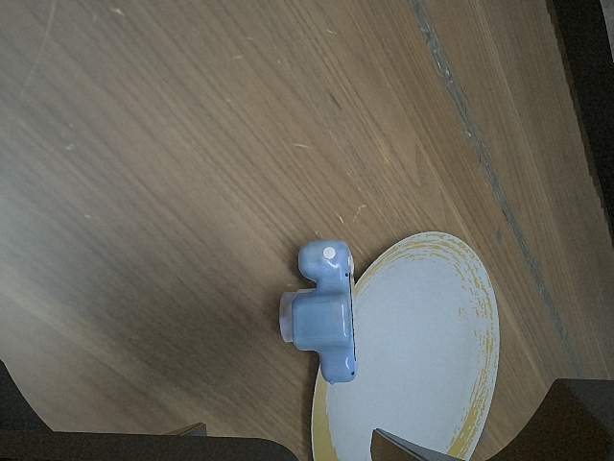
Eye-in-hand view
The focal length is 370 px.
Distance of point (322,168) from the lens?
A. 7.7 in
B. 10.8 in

B.

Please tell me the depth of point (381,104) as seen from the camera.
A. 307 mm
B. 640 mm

A.

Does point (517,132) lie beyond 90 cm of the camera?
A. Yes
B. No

B.

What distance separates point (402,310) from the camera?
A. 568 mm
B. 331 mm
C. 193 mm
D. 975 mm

B.

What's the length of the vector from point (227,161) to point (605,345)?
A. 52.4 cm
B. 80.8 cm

B.

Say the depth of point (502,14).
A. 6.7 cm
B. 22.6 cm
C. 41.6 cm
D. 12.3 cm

C.

